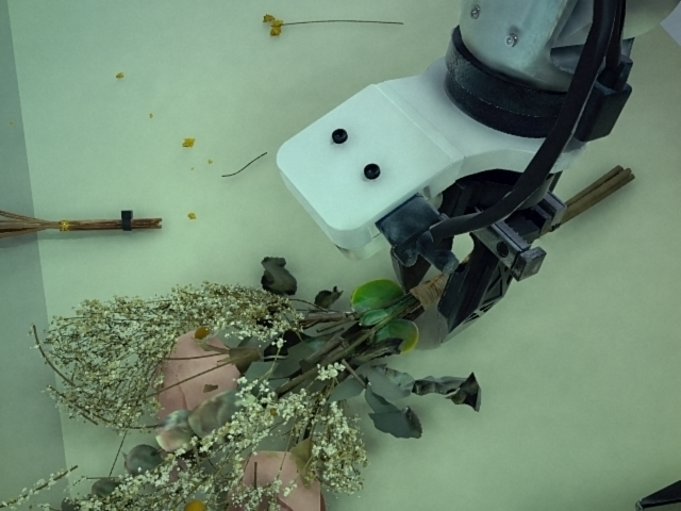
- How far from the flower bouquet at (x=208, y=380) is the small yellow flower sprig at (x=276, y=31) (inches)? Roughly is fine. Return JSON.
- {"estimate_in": 10}
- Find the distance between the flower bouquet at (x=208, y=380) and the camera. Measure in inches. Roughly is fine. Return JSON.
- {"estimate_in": 13}
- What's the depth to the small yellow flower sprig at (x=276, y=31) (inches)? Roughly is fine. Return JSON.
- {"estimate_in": 19}
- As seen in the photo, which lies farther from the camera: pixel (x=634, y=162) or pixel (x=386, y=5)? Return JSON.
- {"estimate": "pixel (x=386, y=5)"}
